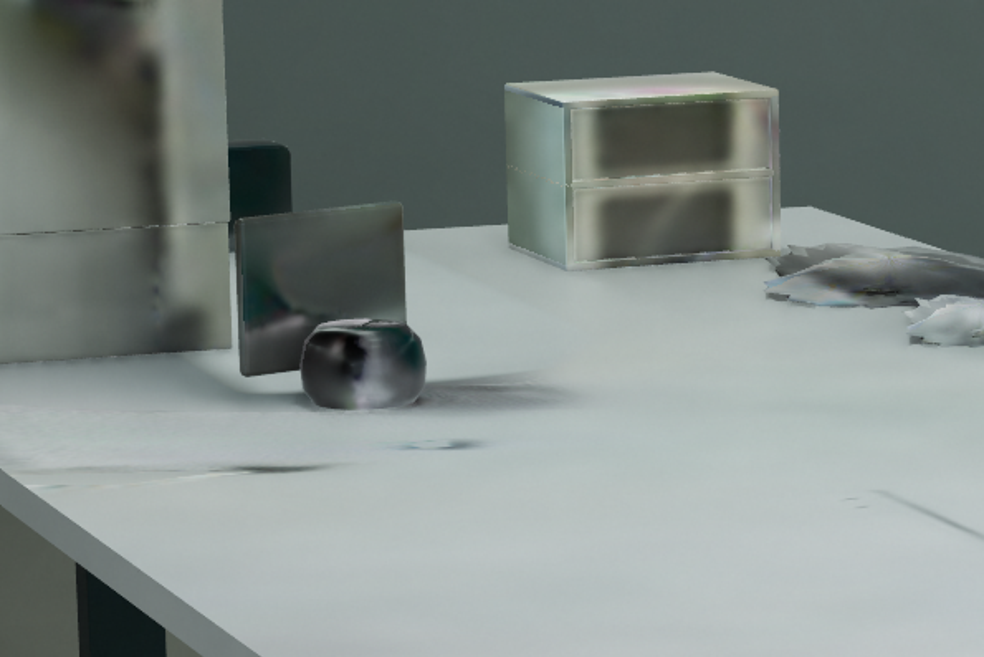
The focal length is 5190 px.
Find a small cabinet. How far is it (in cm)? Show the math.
Location: (718, 172)
Opposite edges: (506, 179), (778, 163)
Apparent size = sqrt((778 - 506)^2 + (179 - 163)^2) = 272 px
Actual size: about 30.1 cm
Distance = focal length * actual size / apparent size = 5190 * 30.1 / 272 = 574.3 cm
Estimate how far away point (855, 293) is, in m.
5.161
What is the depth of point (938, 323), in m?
4.921
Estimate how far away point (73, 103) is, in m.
4.836
